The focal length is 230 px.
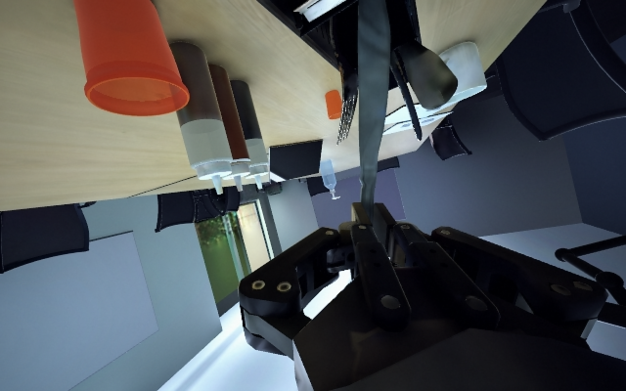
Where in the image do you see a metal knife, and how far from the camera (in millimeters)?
[379, 68], 148 millimeters

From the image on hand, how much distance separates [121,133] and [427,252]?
1.866 feet

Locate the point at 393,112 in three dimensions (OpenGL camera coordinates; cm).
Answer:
(28.6, 29.2, -83.0)

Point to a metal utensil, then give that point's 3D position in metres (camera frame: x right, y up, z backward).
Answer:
(431,76), at (0.073, 0.073, -0.144)

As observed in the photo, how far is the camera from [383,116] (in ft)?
0.506

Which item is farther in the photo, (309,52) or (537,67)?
(537,67)

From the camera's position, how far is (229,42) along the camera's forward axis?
287 mm

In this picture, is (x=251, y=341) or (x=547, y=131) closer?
(x=251, y=341)

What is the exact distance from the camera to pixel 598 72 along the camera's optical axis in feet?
1.971

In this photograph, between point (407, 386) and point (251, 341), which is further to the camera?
point (251, 341)

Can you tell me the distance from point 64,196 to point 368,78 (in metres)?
1.133

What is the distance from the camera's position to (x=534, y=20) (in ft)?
2.428

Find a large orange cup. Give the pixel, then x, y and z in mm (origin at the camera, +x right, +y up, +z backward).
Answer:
(126, 51), at (-142, 110, -178)

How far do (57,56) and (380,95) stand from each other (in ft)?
1.084

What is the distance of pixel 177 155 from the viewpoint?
694 millimetres

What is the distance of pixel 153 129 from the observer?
47.3 cm

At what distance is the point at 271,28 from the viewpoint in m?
0.282

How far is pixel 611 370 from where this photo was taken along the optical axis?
0.036 meters

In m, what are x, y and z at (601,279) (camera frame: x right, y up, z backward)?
(0.444, -0.129, -0.361)

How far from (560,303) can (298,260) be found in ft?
0.293

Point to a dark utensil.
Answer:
[346,70]
